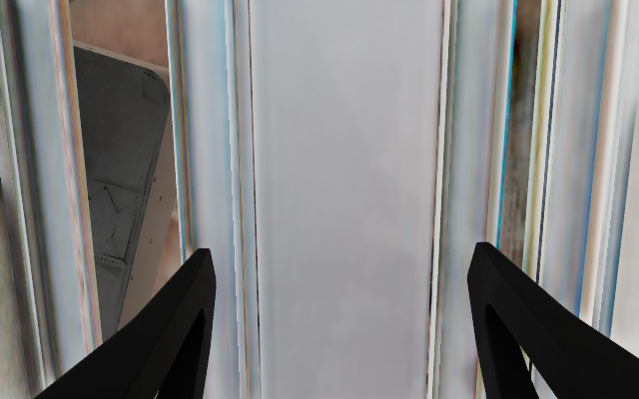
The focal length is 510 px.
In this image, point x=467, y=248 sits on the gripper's right.
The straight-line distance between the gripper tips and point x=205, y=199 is 4.1 cm.
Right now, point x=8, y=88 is 9.5 cm from the gripper tips.
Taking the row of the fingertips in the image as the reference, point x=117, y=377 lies below it.
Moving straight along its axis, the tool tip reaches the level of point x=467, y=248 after 1.0 cm.
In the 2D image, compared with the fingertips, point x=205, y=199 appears higher.
